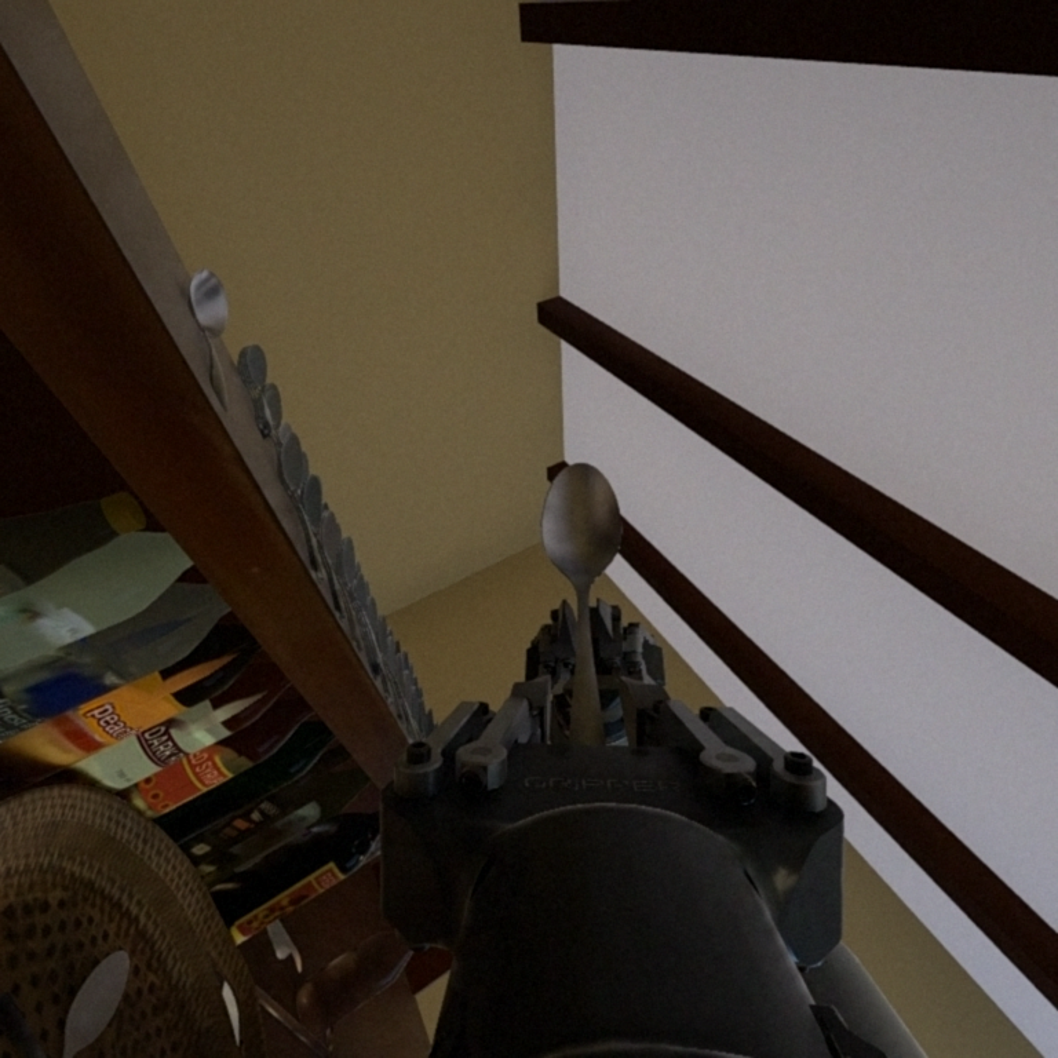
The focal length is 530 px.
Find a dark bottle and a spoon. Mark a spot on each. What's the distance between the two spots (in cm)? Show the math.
Dark bottle: at (353, 836), depth ≈ 73.7 cm
Spoon: at (291, 480), depth ≈ 48.9 cm
Difference in the image plane ≈ 47.2 cm
Depth difference = 73.7 − 48.9 = 24.8 cm
Distance = √(difference in the image plane² + depth difference²) = √(47.2² + 24.8²) = 53.3 cm
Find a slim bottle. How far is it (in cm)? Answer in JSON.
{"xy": [70, 531], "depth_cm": 35.9}
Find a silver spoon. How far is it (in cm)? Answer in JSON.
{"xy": [594, 544], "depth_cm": 29.1}
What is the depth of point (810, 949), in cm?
9.4
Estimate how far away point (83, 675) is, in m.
0.431
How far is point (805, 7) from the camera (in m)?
1.216
